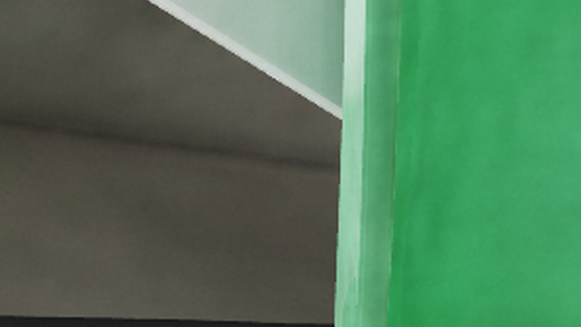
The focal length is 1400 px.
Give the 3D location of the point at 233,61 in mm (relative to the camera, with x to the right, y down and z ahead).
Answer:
(-16, -28, 386)

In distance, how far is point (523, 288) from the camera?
0.18m

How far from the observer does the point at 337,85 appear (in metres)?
0.16

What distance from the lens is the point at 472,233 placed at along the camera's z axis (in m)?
0.17

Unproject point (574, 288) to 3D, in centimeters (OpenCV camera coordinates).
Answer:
(3.6, 1.6, 17.7)

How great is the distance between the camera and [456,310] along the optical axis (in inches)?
6.96

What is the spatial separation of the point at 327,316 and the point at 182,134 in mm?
86

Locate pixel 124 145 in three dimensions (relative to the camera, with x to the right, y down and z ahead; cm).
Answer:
(-4.5, -0.5, 37.9)

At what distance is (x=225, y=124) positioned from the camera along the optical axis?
394mm

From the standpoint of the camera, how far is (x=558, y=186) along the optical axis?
0.558 ft

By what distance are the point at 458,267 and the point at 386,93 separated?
56mm

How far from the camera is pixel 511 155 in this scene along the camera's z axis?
16.8 centimetres

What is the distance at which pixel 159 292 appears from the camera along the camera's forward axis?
12.34 inches

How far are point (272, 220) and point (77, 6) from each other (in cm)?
7.5

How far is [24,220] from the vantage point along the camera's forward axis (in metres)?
0.33
